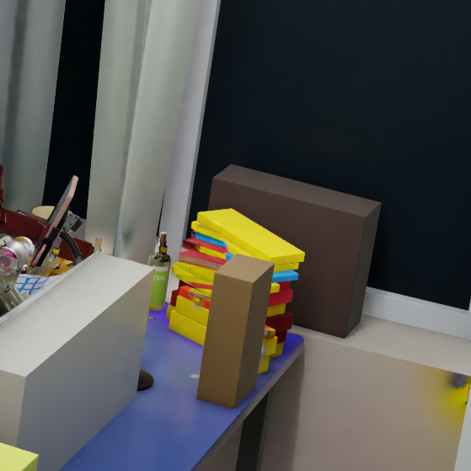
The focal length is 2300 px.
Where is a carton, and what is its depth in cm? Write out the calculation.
Pixel: (242, 355)
Opposite edges: (223, 406), (246, 255)
Apparent span = sqrt((246 - 223)**2 + (406 - 255)**2) = 153 px
Actual span ~ 26.6 cm
Distance from the camera = focal length * actual span / apparent span = 2300 * 26.6 / 153 = 399.9 cm
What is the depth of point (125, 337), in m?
3.854
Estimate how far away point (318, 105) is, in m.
4.451
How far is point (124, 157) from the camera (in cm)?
435.2
